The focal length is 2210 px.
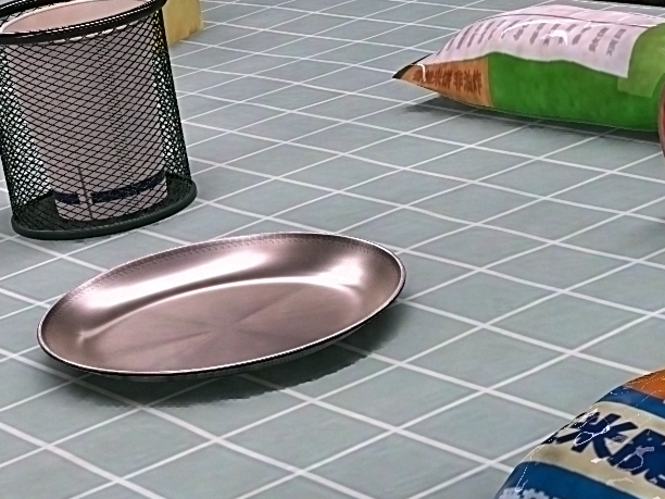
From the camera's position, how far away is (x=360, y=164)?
1.022m

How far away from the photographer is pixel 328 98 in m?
1.156

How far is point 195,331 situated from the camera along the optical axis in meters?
0.831

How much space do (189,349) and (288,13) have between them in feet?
1.969

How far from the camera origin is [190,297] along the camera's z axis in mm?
870

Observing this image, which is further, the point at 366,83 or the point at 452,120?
the point at 366,83

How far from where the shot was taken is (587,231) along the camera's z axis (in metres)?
0.878

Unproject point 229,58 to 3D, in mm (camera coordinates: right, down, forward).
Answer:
(-60, -112, 1293)

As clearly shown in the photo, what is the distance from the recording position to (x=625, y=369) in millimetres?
733

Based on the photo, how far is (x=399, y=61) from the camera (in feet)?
3.977

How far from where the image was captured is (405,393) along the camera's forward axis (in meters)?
0.744

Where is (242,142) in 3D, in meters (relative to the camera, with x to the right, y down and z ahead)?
(-0.044, -0.053, 1.094)

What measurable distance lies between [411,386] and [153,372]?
90mm

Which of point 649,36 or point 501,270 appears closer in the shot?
point 501,270

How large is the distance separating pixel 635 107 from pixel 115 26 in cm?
23.2

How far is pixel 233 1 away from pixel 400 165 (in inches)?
18.42

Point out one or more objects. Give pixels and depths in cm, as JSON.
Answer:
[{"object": "silver metal saucer", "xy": [158, 309], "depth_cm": 86.3}, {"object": "black mesh cup", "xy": [38, 210], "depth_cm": 102.4}]

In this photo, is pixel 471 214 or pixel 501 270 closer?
pixel 501 270
